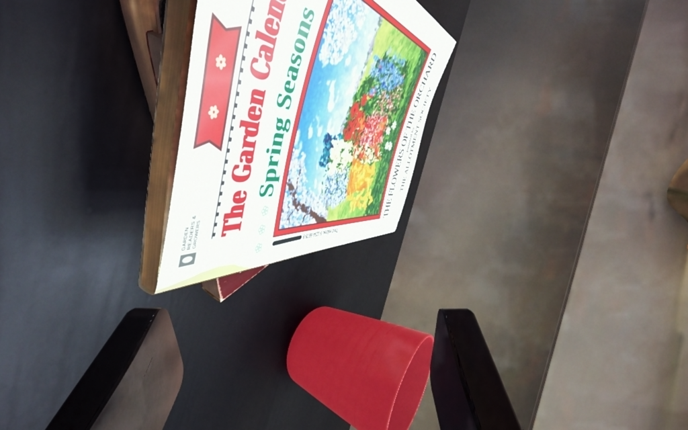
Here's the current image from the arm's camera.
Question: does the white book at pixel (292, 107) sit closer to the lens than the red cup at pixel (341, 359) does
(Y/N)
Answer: Y

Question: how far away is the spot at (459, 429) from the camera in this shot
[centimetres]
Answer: roughly 6.9 cm

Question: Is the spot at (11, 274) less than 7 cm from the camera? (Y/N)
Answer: N

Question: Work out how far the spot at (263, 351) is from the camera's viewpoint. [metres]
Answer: roughly 0.260 m

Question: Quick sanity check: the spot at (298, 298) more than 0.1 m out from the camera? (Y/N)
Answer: Y

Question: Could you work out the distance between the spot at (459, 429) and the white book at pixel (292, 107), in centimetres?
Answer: roughly 12.8 cm

